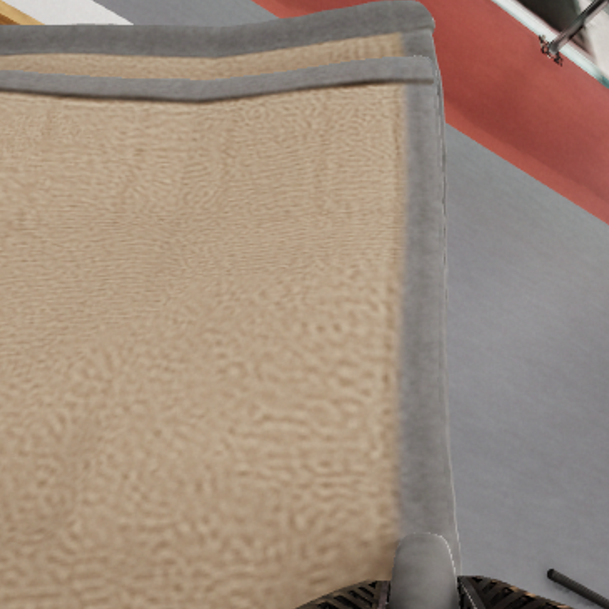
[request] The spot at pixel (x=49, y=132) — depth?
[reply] 11.1 inches.
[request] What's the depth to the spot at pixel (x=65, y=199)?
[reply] 10.4 inches.
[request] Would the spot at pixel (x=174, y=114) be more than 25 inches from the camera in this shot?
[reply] No.
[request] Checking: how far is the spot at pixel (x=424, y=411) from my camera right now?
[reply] 7.3 inches.
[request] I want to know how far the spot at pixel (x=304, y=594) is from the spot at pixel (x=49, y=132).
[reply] 7.3 inches.
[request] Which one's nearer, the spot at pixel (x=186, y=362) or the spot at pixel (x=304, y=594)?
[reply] The spot at pixel (x=304, y=594).
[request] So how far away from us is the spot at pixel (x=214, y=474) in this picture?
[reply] 7.2 inches.
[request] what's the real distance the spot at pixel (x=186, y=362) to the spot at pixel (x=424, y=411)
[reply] 2.3 inches.
